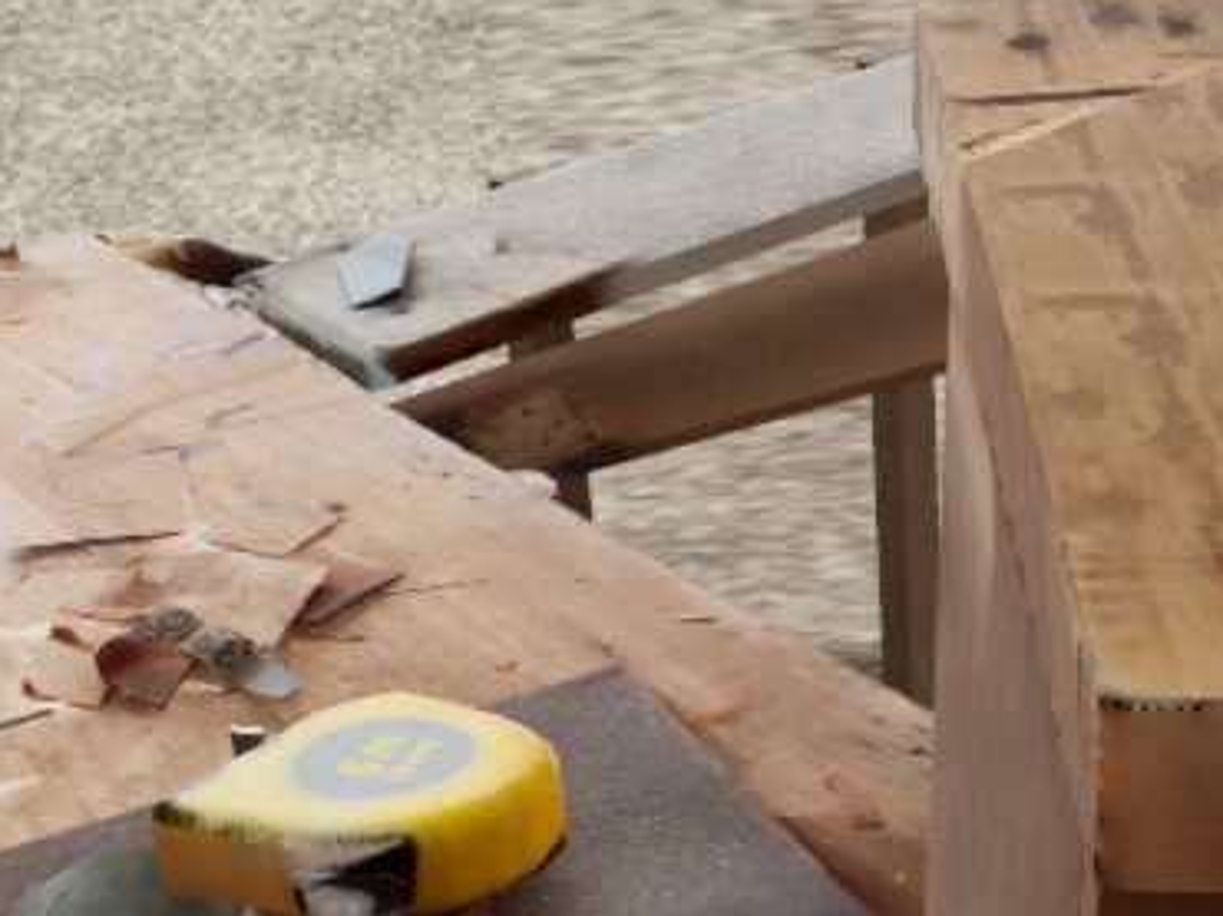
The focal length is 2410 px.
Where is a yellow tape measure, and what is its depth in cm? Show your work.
Location: (461, 795)
Edges: (158, 868), (557, 775)
Span in the image = sqrt((557 - 158)^2 + (868 - 775)^2) = 410 px
True span: about 9.8 cm
Depth = focal length * true span / span in the image = 2410 * 9.8 / 410 = 57.6 cm
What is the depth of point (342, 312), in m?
1.48
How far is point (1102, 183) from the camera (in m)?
0.31
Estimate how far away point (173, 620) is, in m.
0.75
